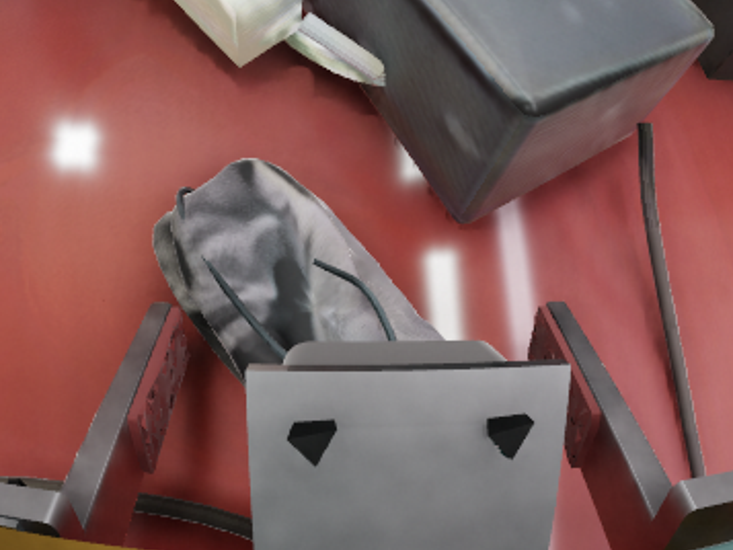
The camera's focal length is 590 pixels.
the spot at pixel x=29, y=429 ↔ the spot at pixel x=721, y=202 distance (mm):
265
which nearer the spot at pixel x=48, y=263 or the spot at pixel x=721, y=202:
spot at pixel x=48, y=263
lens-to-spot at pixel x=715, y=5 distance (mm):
219
